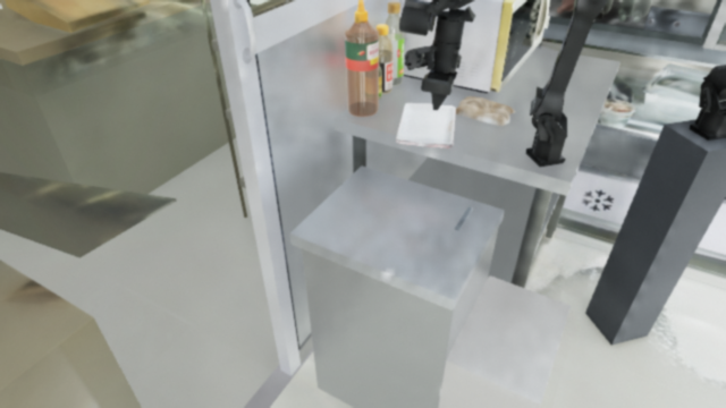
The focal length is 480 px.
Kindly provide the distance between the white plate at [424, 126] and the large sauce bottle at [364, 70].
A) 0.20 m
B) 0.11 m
A) 0.20 m
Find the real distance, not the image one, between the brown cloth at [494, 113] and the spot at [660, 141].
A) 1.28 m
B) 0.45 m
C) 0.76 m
B) 0.45 m
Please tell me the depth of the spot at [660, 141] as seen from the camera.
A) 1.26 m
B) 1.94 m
A) 1.26 m
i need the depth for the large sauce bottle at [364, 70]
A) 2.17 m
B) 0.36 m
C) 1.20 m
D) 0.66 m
C) 1.20 m
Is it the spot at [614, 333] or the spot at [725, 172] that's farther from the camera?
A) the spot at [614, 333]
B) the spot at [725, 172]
A) the spot at [614, 333]
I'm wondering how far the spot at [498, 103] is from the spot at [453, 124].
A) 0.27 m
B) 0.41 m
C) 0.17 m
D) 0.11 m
C) 0.17 m
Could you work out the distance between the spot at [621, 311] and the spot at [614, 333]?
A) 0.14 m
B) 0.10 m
B) 0.10 m
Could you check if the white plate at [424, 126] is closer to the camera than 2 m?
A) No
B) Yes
B) Yes
